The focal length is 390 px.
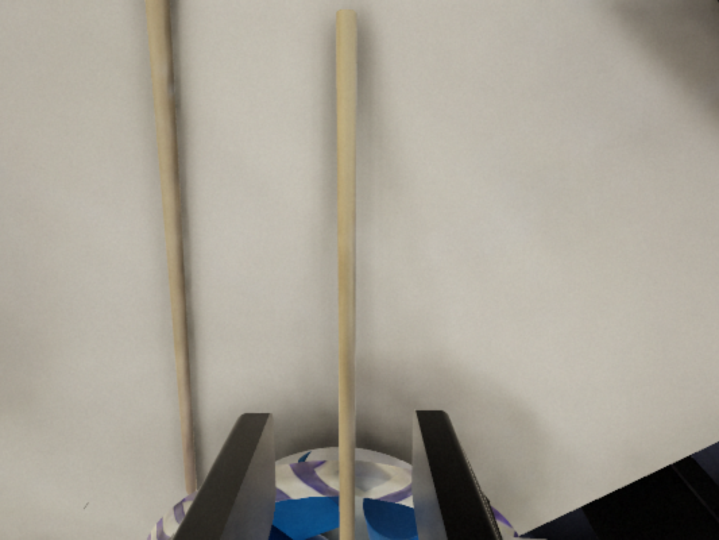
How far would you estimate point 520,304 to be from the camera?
0.447 feet

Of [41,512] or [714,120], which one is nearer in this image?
[714,120]

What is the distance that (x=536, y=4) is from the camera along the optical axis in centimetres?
9.9

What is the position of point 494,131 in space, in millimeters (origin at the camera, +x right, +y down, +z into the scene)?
(39, -40, 112)

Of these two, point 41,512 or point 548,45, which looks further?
point 41,512

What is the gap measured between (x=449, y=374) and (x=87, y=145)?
143 millimetres

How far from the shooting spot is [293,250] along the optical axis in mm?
127

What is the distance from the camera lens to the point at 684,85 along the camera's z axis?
107mm

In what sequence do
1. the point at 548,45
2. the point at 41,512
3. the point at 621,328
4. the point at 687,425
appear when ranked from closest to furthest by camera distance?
the point at 548,45, the point at 621,328, the point at 687,425, the point at 41,512

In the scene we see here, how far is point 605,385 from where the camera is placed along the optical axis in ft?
0.50

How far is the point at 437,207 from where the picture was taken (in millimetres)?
121

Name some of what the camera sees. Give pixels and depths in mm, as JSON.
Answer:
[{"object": "wooden chopstick", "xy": [343, 64], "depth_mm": 96}]

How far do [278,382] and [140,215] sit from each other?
7.8cm

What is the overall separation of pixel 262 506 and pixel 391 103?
10.0 cm

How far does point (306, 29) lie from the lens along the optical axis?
101 mm

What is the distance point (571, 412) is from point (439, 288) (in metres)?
0.08

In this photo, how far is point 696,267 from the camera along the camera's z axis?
130mm

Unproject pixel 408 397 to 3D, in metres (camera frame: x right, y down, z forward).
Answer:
(0.019, 0.051, 0.155)
